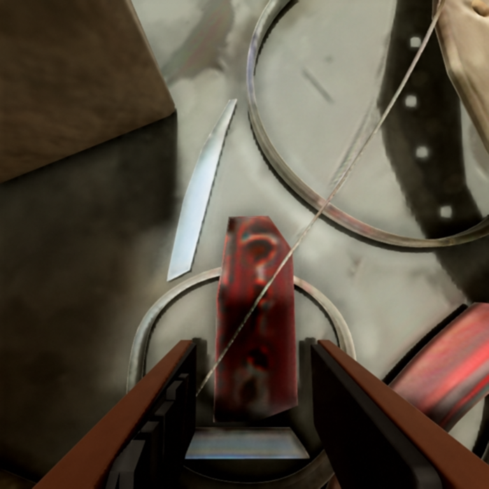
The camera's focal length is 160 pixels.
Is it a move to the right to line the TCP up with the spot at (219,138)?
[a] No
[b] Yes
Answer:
a
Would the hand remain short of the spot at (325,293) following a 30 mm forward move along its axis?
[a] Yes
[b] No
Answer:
b
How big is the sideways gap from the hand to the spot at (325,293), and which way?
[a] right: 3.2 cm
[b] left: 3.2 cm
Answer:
a
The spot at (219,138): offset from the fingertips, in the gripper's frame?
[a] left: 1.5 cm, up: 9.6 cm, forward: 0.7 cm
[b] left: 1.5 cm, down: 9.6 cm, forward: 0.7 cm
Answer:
a
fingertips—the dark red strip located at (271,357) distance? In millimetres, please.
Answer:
11 mm
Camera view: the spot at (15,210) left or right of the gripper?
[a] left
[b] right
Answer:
a
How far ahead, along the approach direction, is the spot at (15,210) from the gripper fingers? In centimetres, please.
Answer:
1.2 cm
